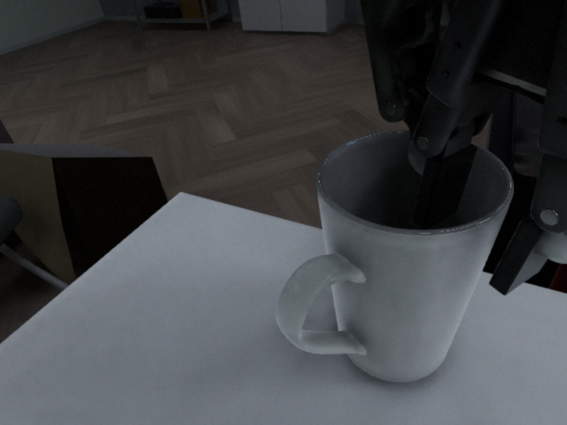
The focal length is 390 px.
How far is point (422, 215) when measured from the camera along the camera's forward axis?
6.47 inches

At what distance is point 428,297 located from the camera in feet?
0.56

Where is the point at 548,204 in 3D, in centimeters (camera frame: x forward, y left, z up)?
(11.0, -7.5, 0.2)

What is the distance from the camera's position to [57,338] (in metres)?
0.28

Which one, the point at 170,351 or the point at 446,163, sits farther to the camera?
the point at 170,351

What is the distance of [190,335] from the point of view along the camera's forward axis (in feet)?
0.90

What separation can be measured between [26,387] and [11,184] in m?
1.11

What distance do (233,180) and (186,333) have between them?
153.1 centimetres

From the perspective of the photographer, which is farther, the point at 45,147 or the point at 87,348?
the point at 45,147

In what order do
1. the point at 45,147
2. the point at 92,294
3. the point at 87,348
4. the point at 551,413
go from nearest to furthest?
the point at 551,413 → the point at 87,348 → the point at 92,294 → the point at 45,147

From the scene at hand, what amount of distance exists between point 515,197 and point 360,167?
0.19 metres

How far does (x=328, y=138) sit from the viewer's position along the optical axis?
200.0 centimetres

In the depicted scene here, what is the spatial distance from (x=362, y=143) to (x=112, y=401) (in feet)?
0.72

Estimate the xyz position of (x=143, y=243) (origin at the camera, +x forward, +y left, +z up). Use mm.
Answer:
(359, 130, -29)

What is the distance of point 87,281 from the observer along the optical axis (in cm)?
32.9

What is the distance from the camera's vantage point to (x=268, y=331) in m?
0.27

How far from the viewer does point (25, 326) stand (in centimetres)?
29.8

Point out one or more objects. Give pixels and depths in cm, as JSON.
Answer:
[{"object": "white cup", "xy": [395, 310], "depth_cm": 17.9}]
